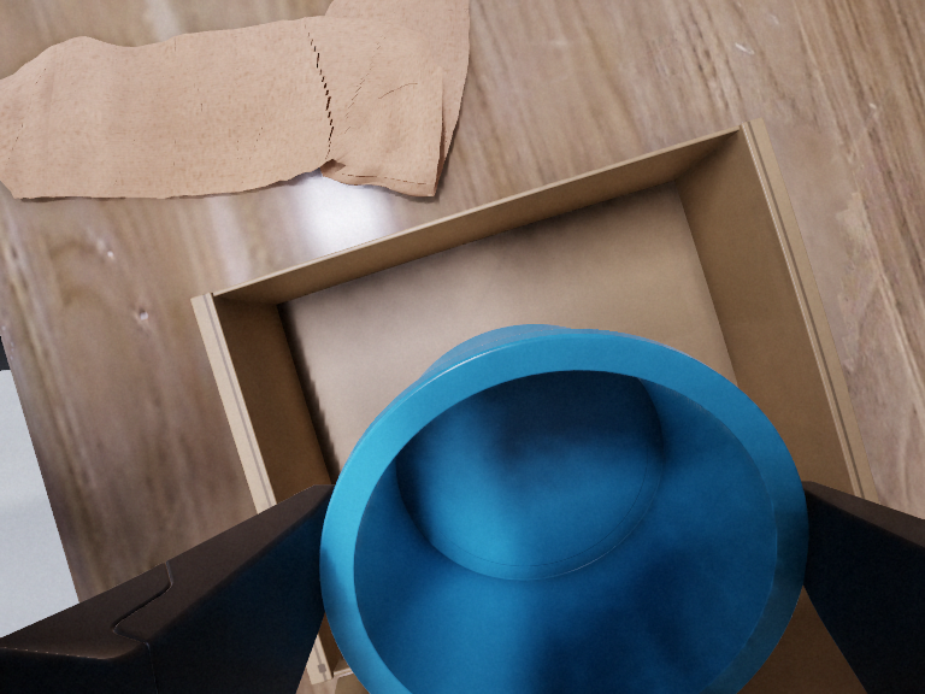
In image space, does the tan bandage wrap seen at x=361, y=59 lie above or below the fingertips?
above
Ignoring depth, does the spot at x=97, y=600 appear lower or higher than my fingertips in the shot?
lower
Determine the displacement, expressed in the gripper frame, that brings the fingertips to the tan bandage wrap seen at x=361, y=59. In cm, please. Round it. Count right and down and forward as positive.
-7, -11, 20
